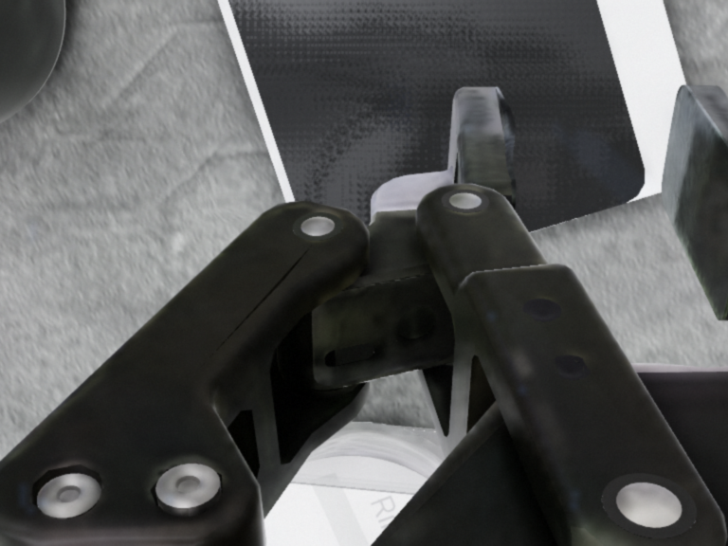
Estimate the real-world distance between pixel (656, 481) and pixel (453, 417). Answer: ~4.0 cm
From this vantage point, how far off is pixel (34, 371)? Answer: ~34.0 cm
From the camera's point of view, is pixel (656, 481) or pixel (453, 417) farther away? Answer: pixel (453, 417)
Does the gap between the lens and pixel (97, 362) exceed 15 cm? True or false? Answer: true
